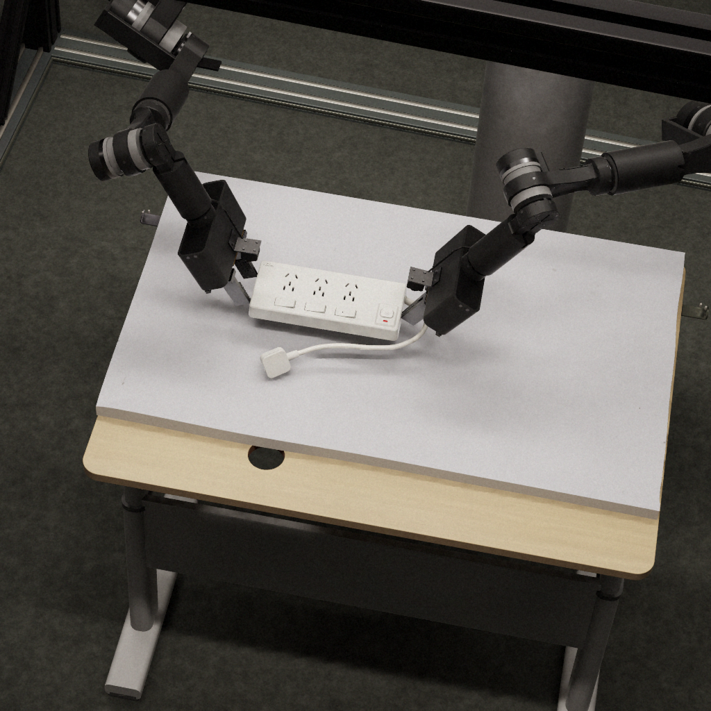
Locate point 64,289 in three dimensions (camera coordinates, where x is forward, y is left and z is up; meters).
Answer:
(3.774, 0.556, 0.127)

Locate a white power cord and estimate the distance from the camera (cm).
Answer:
(275,362), 281.3 cm

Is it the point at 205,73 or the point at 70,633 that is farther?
the point at 205,73

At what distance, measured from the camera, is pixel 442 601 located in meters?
3.028

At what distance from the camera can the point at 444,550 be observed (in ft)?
9.656

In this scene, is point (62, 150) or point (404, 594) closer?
point (404, 594)

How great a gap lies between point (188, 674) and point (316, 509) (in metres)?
0.656

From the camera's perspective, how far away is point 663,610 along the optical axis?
132.79 inches

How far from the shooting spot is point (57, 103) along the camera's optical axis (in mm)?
4106

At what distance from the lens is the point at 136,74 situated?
4155mm

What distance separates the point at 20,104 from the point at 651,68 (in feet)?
9.721

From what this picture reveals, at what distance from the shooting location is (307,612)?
333.3 centimetres

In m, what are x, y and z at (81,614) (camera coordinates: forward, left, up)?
(3.307, 0.458, -0.433)

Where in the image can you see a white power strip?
(304, 295)

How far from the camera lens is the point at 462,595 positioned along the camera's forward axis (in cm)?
300.5

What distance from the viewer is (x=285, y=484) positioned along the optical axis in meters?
2.734

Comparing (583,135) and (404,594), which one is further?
(583,135)

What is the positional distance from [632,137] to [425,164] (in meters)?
0.441

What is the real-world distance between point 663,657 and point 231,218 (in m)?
1.107
